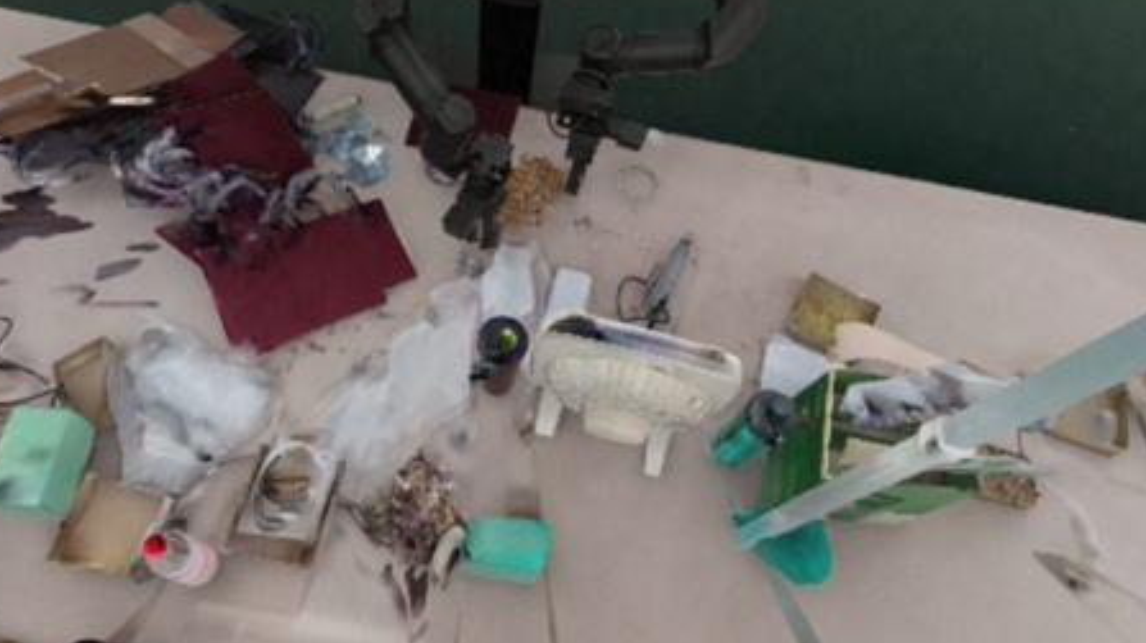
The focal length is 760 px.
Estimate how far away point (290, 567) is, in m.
1.250
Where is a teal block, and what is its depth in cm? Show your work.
Location: (521, 559)
Edges: (464, 542), (545, 554)
Size in pixels = √((545 - 464)² + (554 - 542)²) = 82 px
Real size ≈ 12.4 cm
Distance from the camera = focal length · real size / size in pixels = 760 · 12.4 / 82 = 114.9 cm
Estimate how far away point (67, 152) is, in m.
1.473
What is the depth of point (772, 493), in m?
1.283
